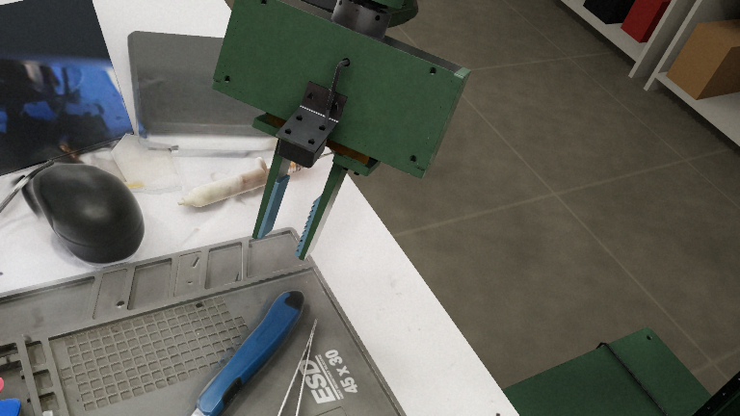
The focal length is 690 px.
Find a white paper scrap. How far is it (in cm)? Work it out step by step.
Pixel: (145, 168)
Edges: (117, 164), (171, 158)
Size in the image = √((171 - 117)² + (164 - 158)²) = 54 px
Real size ≈ 4.8 cm
Distance = focal length × real size / size in the image = 690 × 4.8 / 54 = 61.3 cm
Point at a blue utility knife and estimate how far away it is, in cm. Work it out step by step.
Pixel: (250, 361)
Edges: (239, 347), (262, 366)
Size in the image = √((262 - 239)² + (366 - 347)²) = 30 px
Real size ≈ 2.3 cm
Distance = focal length × real size / size in the image = 690 × 2.3 / 30 = 52.9 cm
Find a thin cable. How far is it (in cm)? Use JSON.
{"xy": [18, 188], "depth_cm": 57.4}
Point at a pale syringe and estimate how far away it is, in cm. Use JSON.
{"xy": [212, 195], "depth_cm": 61.3}
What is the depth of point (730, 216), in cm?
210.5
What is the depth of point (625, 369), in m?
1.236
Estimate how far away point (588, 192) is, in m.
2.023
